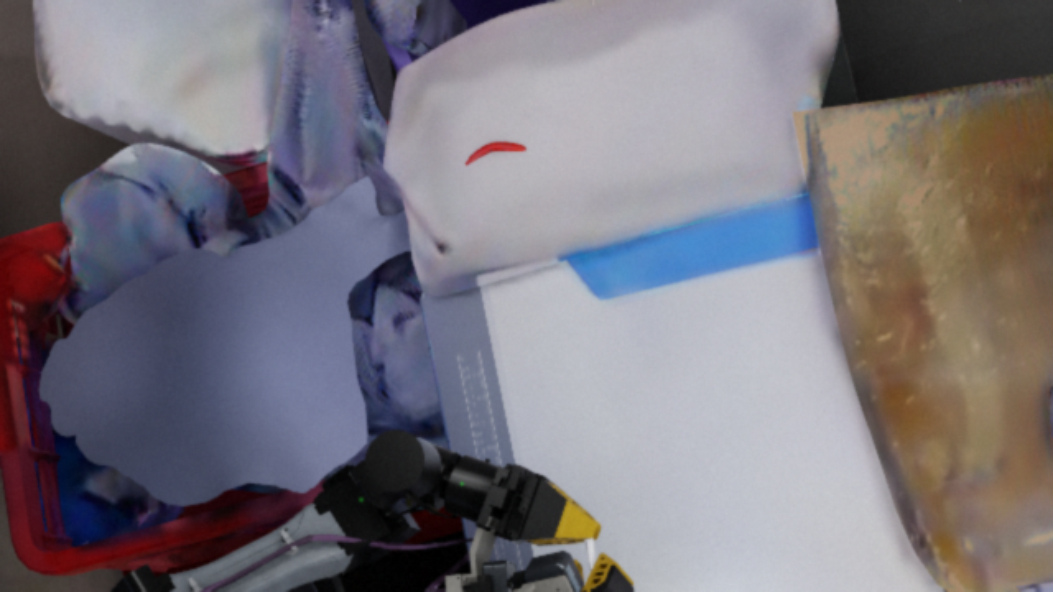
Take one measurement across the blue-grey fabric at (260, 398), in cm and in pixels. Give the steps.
Physical size ≈ 30.5 cm
Endpoints: (200, 248), (299, 493)
Size in the image = sqrt((299 - 200)^2 + (493 - 248)^2) = 264 px
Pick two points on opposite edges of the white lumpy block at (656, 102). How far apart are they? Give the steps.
Physical size ≈ 50.6 cm
Endpoints: (390, 178), (835, 52)
Size in the image = sqrt((835 - 390)^2 + (178 - 52)^2) = 462 px
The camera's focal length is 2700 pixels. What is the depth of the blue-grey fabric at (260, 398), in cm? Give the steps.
Distance = focal length * physical size / size in the image = 2700 * 30.5 / 264 = 311.9 cm
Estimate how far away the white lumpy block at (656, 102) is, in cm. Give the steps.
Distance = focal length * physical size / size in the image = 2700 * 50.6 / 462 = 295.7 cm
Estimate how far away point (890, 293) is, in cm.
271.9
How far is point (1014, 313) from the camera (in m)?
2.69
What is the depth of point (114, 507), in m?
3.16
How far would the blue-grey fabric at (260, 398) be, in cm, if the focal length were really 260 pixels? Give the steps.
Distance = focal length * physical size / size in the image = 260 * 30.5 / 264 = 30.0 cm
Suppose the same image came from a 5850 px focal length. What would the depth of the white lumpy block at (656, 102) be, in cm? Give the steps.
Distance = focal length * physical size / size in the image = 5850 * 50.6 / 462 = 640.7 cm
